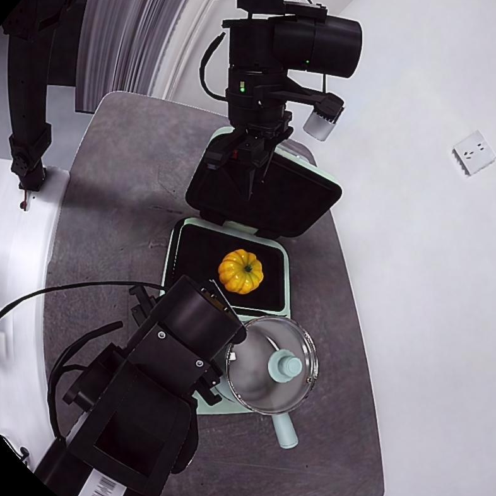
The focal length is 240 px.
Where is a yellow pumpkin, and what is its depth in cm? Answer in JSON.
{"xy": [236, 268], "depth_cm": 39.8}
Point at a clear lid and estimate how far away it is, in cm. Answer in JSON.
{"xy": [278, 378], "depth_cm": 28.6}
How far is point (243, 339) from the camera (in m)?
0.23
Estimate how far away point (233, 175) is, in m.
0.27
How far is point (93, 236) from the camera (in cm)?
35.8
